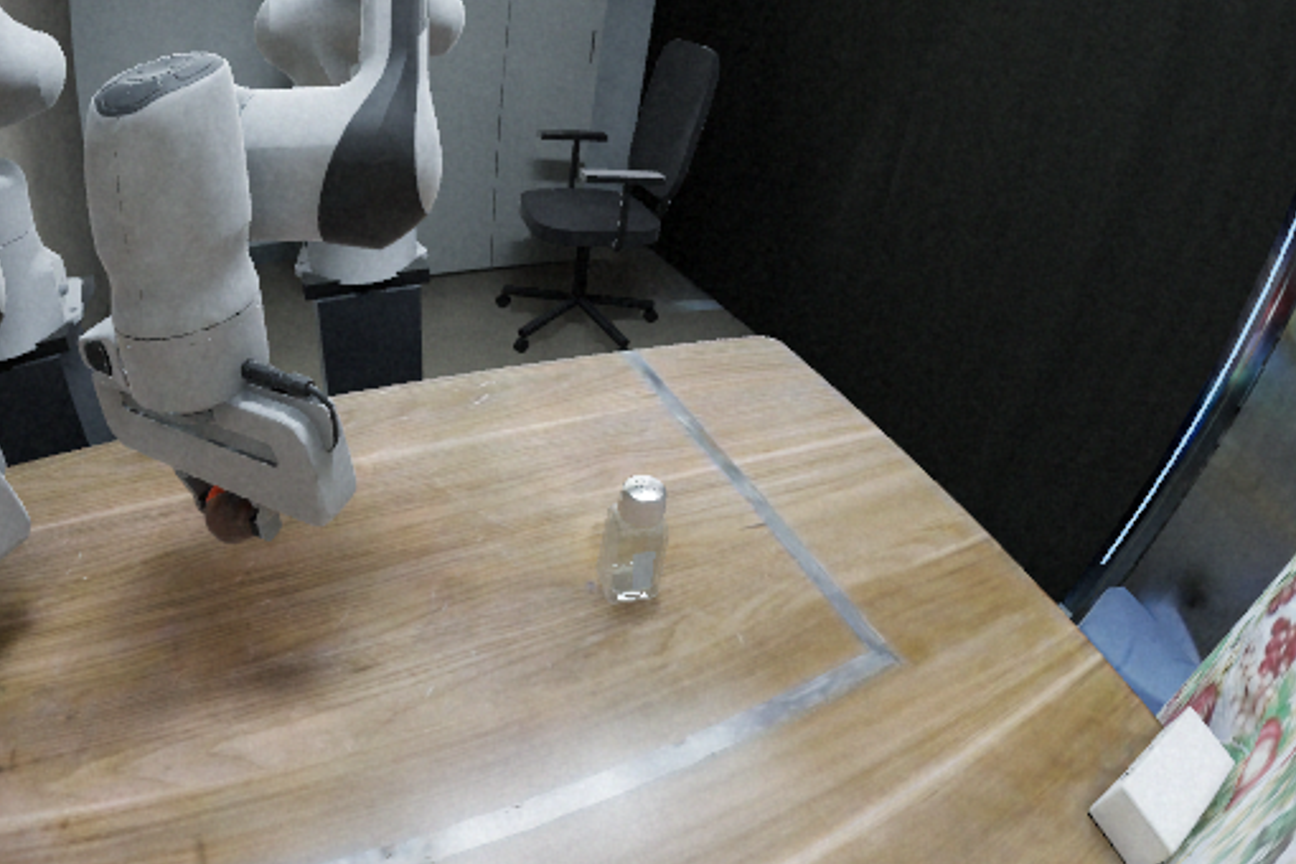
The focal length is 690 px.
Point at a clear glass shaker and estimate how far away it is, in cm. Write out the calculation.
Location: (639, 557)
Opposite edges: (600, 550), (663, 562)
Apparent size = sqrt((663 - 600)^2 + (562 - 550)^2) = 64 px
Actual size: about 4.7 cm
Depth = focal length * actual size / apparent size = 690 * 4.7 / 64 = 50.7 cm
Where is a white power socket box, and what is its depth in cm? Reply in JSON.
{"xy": [1137, 806], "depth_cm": 35.5}
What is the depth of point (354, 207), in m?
0.333
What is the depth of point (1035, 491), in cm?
171.8
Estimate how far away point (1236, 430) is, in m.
1.178
